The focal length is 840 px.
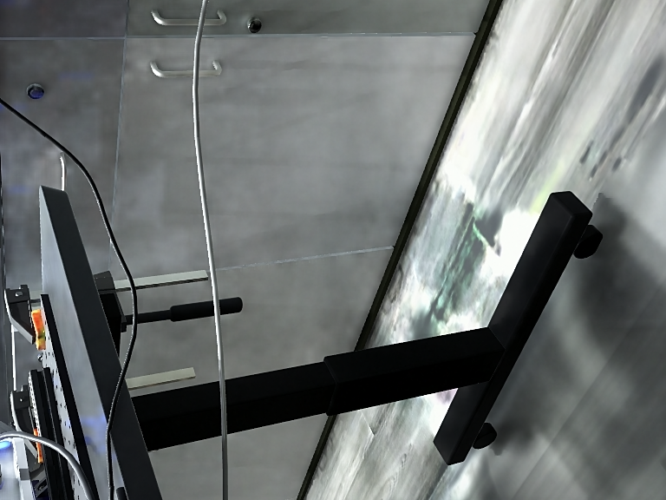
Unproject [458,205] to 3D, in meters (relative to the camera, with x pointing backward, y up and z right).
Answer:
(-1.541, 0.082, 0.229)

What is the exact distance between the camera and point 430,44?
1385 millimetres

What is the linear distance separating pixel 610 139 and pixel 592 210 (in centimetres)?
10.9

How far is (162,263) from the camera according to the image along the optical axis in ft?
4.907

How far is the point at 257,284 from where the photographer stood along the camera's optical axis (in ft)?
5.376

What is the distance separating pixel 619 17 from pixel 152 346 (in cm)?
102.8

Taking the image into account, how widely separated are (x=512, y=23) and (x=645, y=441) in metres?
0.670

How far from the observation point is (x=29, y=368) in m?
1.437

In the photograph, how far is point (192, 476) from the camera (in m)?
2.062

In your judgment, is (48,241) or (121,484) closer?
(121,484)

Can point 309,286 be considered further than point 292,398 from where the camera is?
Yes

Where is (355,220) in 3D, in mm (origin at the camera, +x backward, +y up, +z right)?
(-1621, 57, 44)

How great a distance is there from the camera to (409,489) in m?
1.818

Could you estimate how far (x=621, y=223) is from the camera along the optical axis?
1187 millimetres

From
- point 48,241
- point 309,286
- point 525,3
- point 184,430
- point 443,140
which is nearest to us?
point 48,241

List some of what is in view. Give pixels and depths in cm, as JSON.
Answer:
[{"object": "clamp", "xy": [33, 322], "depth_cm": 98.3}, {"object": "white cable", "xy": [196, 122], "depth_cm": 79.0}]

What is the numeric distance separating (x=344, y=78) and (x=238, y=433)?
98.7cm

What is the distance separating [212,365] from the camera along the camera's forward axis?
1.769 metres
